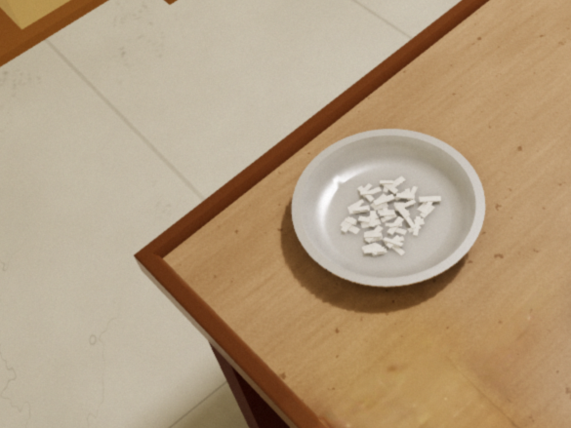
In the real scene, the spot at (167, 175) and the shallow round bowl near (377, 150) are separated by 82 cm, point to point.
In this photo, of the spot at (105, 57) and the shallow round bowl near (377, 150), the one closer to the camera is the shallow round bowl near (377, 150).
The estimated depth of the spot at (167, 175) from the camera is 172 cm.
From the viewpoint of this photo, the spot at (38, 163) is 180 cm away.
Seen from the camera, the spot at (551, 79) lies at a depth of 103 cm.
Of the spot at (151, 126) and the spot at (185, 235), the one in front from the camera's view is the spot at (185, 235).
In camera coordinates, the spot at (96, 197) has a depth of 172 cm.
